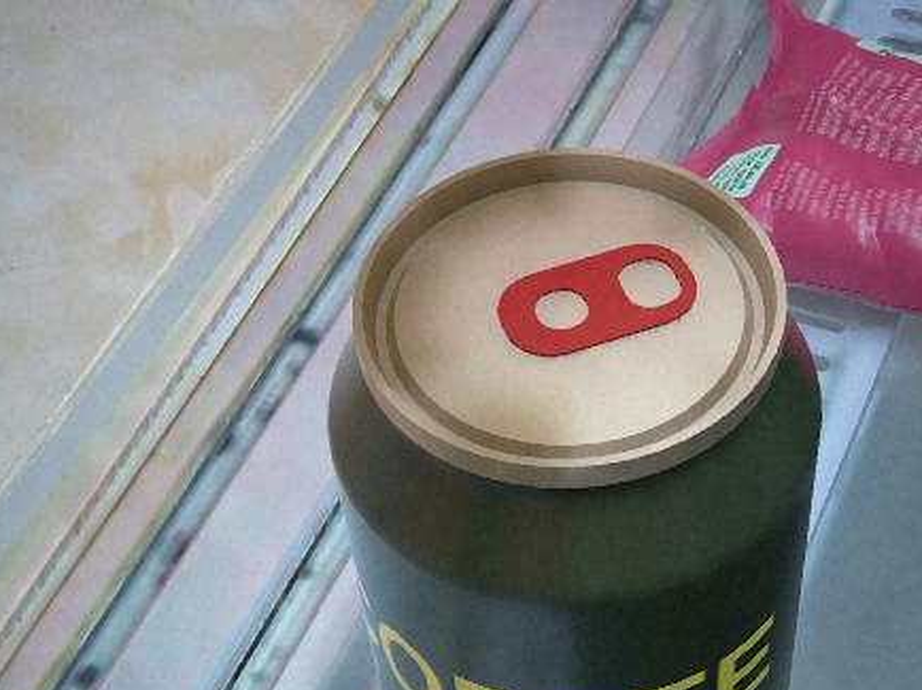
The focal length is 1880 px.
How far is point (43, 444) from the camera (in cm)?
38.0
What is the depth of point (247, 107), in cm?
43.8
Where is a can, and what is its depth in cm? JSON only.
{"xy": [595, 361], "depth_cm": 22.8}
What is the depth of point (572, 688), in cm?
24.5
